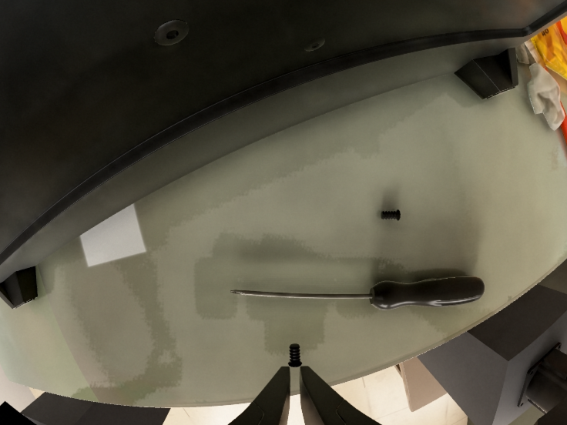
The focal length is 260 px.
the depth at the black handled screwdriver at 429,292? 12.1 cm
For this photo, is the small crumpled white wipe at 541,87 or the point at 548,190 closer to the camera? The small crumpled white wipe at 541,87
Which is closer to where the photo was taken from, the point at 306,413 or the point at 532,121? The point at 306,413
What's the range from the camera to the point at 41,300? 13.6 cm
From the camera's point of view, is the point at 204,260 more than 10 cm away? Yes
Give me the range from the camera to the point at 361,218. 13.5 cm
